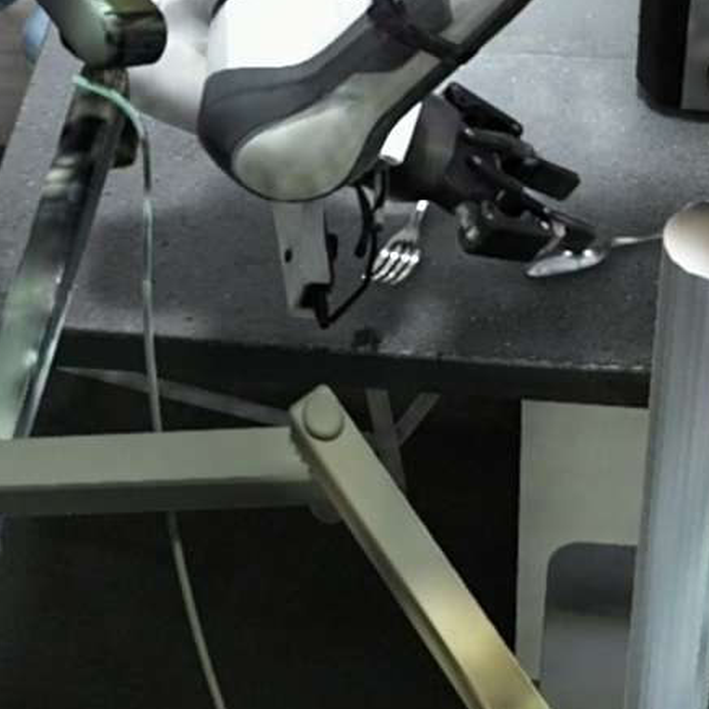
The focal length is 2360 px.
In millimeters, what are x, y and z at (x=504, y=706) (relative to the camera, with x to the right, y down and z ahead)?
(63, 148, 993)

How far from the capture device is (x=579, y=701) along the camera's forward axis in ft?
4.622

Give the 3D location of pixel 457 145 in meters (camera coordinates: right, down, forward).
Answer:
(0.065, -0.131, 1.485)

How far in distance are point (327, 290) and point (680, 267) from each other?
0.792 meters

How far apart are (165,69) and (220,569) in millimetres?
1322

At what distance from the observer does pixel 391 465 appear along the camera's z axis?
2.507m

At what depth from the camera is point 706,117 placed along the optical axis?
1.659 m

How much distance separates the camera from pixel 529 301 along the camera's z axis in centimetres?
154.6

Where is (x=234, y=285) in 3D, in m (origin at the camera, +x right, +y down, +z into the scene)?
(-0.079, -0.046, 1.565)

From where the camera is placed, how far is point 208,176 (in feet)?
5.369

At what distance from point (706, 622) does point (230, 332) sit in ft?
2.591

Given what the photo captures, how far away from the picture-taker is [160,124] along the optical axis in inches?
65.92

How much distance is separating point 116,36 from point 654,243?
0.587 meters

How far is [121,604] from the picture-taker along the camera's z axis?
2.585 m

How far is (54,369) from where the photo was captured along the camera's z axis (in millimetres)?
2821

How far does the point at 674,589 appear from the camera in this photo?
2.512ft
